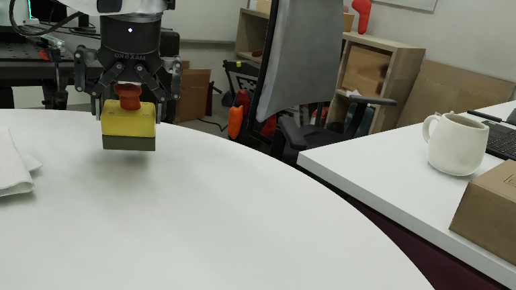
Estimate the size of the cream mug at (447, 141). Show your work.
Actual size: about 13.9 cm
Endpoints: (422, 133), (484, 153)
Size in the image = sqrt((484 - 422)^2 + (153 - 133)^2) = 65 px
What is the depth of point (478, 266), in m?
0.513
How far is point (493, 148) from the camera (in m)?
0.909
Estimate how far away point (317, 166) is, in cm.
69.7
